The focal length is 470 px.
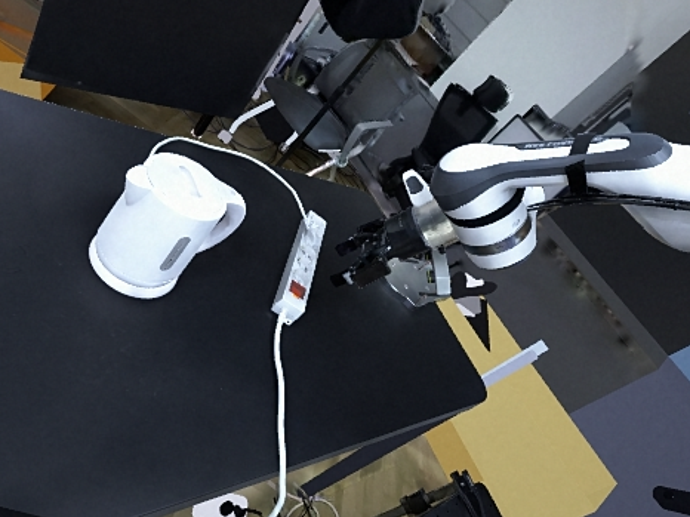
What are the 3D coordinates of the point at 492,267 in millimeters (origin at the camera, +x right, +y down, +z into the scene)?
(199, 12, 644)

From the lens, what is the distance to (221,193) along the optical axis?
0.665 metres

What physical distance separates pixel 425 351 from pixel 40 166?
2.793 ft

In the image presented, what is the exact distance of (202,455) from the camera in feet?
1.959

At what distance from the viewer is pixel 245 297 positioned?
826 millimetres

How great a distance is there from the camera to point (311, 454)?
0.712 meters

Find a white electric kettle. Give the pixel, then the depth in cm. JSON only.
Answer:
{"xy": [126, 243], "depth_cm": 61.7}

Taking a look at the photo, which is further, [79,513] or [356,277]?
[356,277]

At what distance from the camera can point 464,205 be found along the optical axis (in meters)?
0.585

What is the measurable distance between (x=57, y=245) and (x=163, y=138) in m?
0.391

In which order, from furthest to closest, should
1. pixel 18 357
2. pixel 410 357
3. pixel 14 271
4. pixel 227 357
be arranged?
pixel 410 357, pixel 227 357, pixel 14 271, pixel 18 357

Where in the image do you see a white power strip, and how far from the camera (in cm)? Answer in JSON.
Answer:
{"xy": [296, 268], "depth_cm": 91.0}

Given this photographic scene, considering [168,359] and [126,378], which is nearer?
[126,378]

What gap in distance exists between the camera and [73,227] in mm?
678

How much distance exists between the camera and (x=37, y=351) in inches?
21.30

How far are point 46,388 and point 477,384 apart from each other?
0.939 meters

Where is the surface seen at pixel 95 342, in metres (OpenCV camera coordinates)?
(-0.321, 0.108, 0.594)

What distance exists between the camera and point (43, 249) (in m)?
0.625

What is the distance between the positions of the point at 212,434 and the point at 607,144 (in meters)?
0.590
